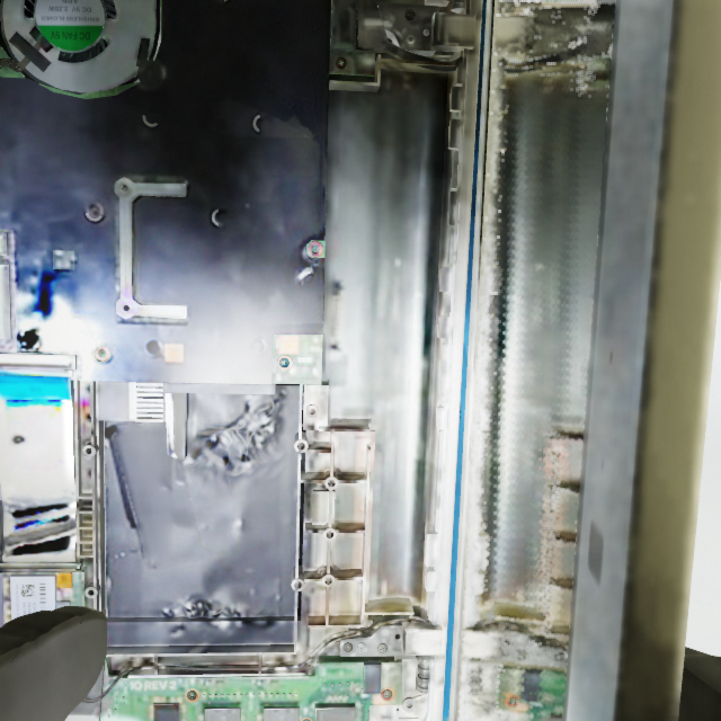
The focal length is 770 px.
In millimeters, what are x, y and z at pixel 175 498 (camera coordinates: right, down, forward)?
(-70, 52, 291)

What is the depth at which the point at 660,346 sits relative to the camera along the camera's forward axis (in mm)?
81

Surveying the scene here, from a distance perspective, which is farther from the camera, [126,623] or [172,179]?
[126,623]

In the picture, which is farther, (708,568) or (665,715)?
(708,568)

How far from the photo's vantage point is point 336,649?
11.62 inches

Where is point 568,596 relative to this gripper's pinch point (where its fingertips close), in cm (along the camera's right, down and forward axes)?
(3.3, -1.1, 0.3)

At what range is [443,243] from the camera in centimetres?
28.2

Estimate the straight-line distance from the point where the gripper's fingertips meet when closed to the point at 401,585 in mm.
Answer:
196

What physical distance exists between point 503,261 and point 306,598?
0.164 metres

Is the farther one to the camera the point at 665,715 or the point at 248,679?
the point at 248,679

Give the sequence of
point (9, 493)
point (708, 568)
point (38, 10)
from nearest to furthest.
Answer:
point (38, 10), point (9, 493), point (708, 568)

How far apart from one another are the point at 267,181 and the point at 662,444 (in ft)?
0.680

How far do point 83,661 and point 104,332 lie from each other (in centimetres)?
18.0

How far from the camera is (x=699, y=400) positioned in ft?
0.268

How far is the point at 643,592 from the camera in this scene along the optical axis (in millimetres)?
85

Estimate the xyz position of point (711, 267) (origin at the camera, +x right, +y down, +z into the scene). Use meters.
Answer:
(0.036, -0.010, 0.080)

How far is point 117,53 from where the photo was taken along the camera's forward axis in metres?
0.257

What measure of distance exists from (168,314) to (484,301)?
11.2cm

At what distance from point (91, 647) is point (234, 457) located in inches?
7.19

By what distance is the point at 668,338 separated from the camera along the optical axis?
3.18 inches

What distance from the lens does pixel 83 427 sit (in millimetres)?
278

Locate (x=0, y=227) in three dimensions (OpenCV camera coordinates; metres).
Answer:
(-0.123, -0.046, 0.263)

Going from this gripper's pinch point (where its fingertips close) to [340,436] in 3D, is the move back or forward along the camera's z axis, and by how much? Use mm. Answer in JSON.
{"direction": "forward", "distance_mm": 175}

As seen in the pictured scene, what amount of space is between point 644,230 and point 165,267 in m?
0.211

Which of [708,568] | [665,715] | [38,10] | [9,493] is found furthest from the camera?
[708,568]

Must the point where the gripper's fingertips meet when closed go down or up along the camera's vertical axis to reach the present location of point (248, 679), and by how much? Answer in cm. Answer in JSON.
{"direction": "down", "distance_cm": 7.5}

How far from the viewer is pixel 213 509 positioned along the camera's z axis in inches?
11.51
